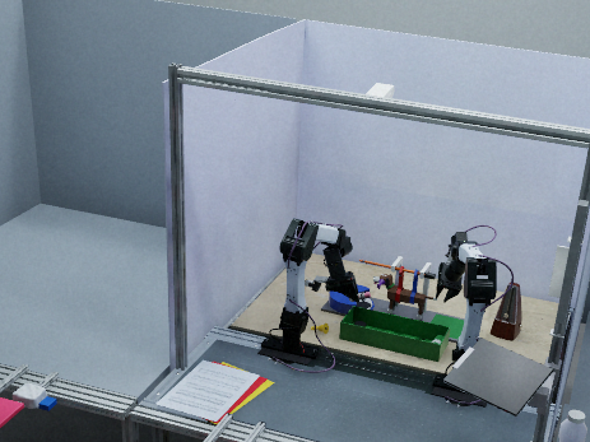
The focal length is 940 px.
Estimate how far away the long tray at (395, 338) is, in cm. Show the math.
Physical size ≈ 38.5 cm
Edges: (341, 321), (447, 345)
Apparent size = sqrt((447 - 341)^2 + (345 - 321)^2) = 109 px
Distance = focal length * physical size / apparent size = 940 * 38.5 / 109 = 332.0 cm
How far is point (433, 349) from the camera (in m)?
3.226
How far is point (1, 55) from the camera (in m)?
3.832
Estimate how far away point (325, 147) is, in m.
3.747
